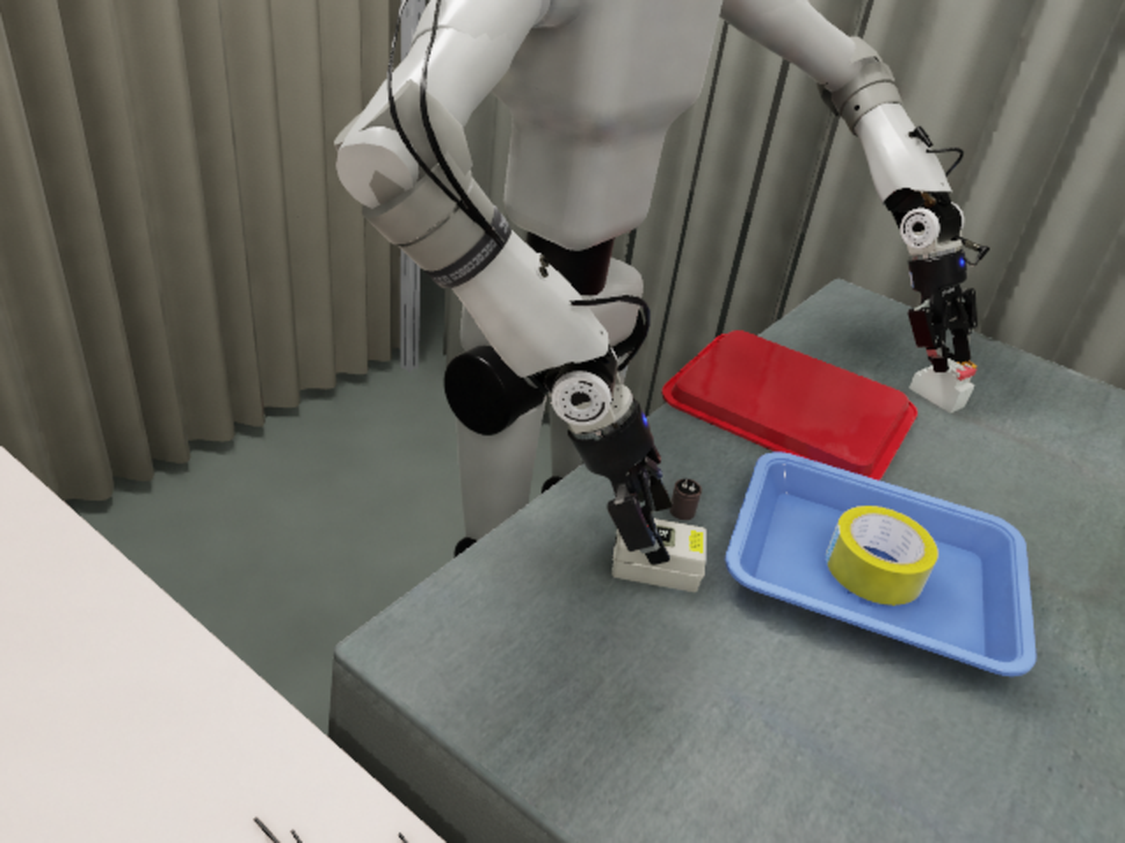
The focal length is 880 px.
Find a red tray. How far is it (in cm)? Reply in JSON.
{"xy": [802, 387], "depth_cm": 127.7}
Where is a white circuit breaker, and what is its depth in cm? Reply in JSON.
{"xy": [950, 394], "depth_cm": 130.5}
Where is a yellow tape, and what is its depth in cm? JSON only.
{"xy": [874, 524], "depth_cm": 101.9}
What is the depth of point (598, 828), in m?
0.727
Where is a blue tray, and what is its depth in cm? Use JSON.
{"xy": [769, 559], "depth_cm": 100.6}
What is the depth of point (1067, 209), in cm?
140.0
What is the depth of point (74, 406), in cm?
181.8
